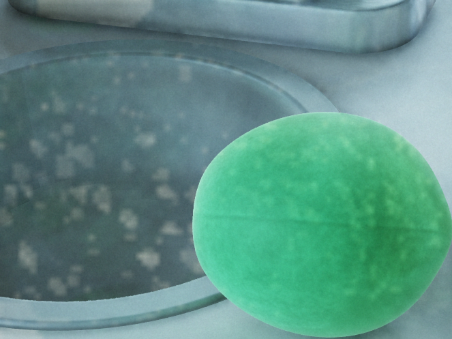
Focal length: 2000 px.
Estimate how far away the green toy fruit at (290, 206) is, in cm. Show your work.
Real size: about 6.8 cm
Edges: (208, 165), (434, 278)
Size in pixels = sqrt((434 - 208)^2 + (278 - 165)^2) = 253 px
Depth = focal length * real size / size in pixels = 2000 * 6.8 / 253 = 53.8 cm
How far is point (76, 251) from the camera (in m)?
0.700
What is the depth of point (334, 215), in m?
0.522
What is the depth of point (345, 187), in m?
0.523
